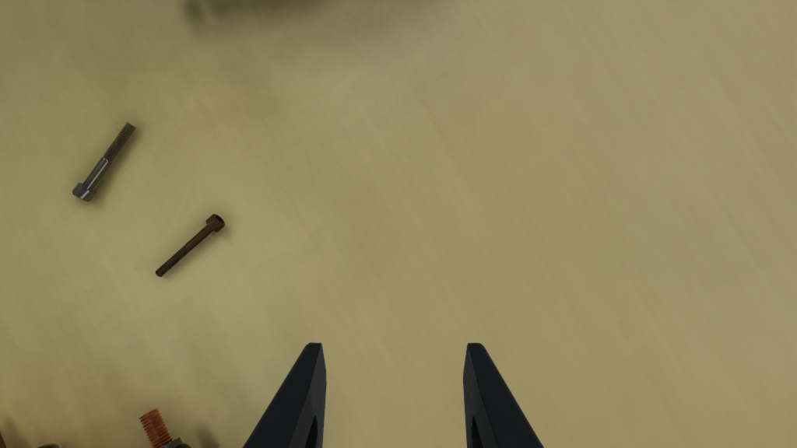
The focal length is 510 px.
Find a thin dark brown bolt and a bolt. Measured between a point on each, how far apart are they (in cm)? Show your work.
Thin dark brown bolt: pixel (218, 225), depth ≈ 22.3 cm
Bolt: pixel (85, 189), depth ≈ 22.7 cm
Difference in the image plane ≈ 6.3 cm
Depth difference = 22.7 − 22.3 = 0.4 cm
Straight-line distance = √(difference in the image plane² + depth difference²) = √(6.3² + 0.4²) = 6.3 cm
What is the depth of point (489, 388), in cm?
9.7
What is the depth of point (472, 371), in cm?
10.6
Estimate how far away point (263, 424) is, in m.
0.088
